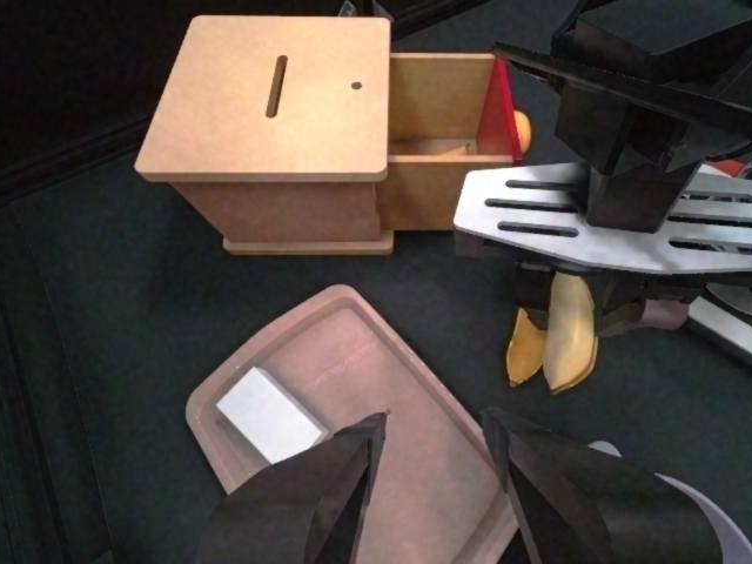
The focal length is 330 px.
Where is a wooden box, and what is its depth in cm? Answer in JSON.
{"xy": [270, 102], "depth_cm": 22.2}
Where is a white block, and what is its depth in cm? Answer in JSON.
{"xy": [260, 425], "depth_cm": 22.3}
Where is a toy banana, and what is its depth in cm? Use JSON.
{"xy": [566, 317], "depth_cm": 22.4}
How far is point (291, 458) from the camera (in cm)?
8.9
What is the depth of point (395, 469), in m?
0.234
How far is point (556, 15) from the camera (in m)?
0.442
